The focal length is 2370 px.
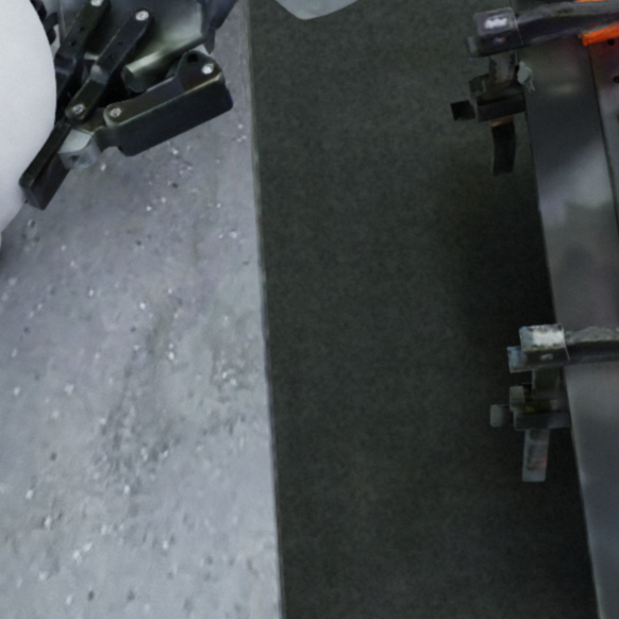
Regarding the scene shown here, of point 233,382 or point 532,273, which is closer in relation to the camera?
point 233,382

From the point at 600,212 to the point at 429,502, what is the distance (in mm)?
870

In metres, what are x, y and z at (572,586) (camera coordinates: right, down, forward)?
(0.245, 0.258, 2.224)

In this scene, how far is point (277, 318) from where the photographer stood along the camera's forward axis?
2335 millimetres

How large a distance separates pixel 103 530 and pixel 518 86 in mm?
434

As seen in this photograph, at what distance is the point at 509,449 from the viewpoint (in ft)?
7.459

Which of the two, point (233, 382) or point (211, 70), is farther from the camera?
point (233, 382)

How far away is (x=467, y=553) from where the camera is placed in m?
2.242

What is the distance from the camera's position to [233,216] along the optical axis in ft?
4.325

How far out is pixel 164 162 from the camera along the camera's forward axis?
1.332m

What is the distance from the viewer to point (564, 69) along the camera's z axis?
1.462 m

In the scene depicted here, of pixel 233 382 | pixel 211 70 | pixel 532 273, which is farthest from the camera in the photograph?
pixel 532 273

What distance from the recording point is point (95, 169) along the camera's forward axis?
4.375ft

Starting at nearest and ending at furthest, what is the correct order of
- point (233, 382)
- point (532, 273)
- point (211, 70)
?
point (211, 70)
point (233, 382)
point (532, 273)

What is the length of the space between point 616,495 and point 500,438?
0.909 meters

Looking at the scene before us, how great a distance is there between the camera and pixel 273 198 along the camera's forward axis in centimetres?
237.8

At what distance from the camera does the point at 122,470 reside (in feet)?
4.174

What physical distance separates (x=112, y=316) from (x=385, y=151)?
1112 millimetres

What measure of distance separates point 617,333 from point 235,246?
226 mm

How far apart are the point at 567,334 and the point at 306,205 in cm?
102.9

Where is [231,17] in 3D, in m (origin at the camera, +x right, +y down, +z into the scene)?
(-0.045, -0.168, 1.360)

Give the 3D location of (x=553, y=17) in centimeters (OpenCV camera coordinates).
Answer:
(14.6, -17.5, 142.8)
